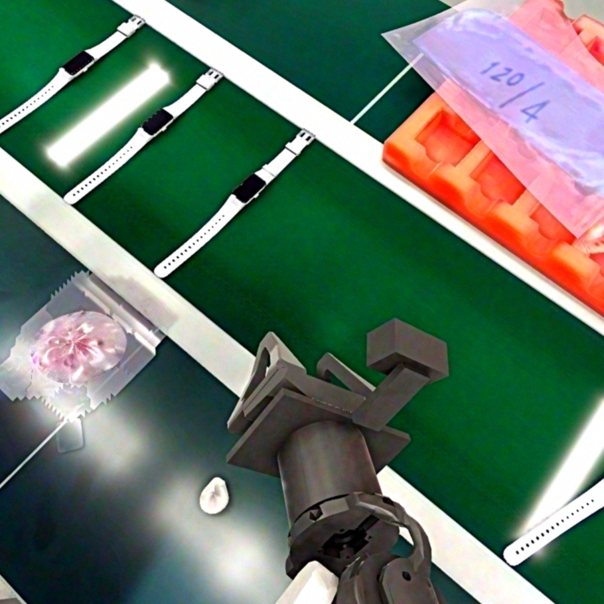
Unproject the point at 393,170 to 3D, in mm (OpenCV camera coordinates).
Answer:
(116, -167, 752)

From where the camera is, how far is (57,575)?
1.875ft

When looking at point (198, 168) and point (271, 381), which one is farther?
point (198, 168)

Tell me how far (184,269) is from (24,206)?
0.709ft

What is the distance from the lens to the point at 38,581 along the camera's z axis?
1.870ft

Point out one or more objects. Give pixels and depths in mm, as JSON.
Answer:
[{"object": "translucent bag", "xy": [599, 162], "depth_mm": 687}]

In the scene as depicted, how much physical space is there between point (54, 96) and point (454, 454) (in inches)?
26.79

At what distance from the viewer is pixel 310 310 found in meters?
0.680

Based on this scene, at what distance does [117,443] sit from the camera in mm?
620

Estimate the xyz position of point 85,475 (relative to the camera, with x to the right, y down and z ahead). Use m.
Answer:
(-0.219, 0.175, 0.608)

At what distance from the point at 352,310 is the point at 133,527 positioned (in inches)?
12.64

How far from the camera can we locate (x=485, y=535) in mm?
585

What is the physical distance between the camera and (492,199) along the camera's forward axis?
2.367 ft

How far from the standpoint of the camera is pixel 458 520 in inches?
23.25

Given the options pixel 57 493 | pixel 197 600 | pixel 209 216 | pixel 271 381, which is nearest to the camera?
pixel 271 381

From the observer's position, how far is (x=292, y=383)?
36.4cm

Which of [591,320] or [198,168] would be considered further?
[198,168]

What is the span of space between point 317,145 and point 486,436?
16.35 inches
